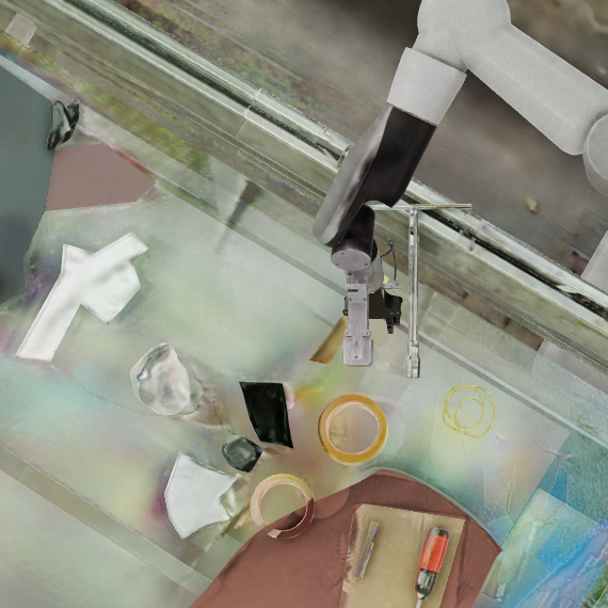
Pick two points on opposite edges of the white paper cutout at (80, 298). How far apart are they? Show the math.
Actual size ≈ 11.4 cm
Endpoints: (53, 286), (117, 314)
Apparent size = sqrt((117 - 53)^2 + (314 - 286)^2) = 70 px
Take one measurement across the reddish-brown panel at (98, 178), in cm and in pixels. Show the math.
Actual size ≈ 9.9 cm
Endpoints: (94, 145), (101, 204)
Apparent size = sqrt((101 - 94)^2 + (204 - 145)^2) = 59 px
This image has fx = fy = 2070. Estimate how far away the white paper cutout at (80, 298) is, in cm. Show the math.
Depth = focal length * actual size / apparent size = 2070 * 11.4 / 70 = 337.1 cm
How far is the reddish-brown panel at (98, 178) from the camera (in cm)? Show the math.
Depth = focal length * actual size / apparent size = 2070 * 9.9 / 59 = 347.3 cm
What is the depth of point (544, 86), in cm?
283.8
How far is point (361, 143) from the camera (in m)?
2.927
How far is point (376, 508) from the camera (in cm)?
322.7
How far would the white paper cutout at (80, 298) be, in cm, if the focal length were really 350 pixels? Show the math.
Depth = focal length * actual size / apparent size = 350 * 11.4 / 70 = 57.0 cm
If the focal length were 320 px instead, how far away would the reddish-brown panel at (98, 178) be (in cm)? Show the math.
Depth = focal length * actual size / apparent size = 320 * 9.9 / 59 = 53.7 cm
